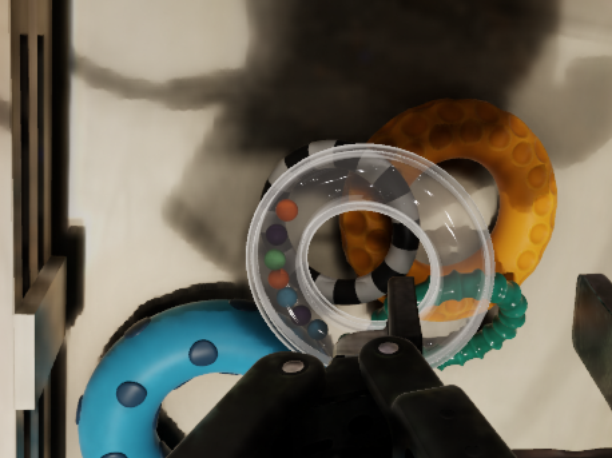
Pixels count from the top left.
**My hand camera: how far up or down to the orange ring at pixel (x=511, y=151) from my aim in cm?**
2.7 up

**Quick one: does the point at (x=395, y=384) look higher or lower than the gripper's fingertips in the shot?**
lower

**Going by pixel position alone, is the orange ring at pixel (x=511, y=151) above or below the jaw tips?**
above

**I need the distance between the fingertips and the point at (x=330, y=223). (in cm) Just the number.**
9.1

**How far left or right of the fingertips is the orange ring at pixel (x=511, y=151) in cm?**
1.7 to the right

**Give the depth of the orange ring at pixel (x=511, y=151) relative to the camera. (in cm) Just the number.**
23.0

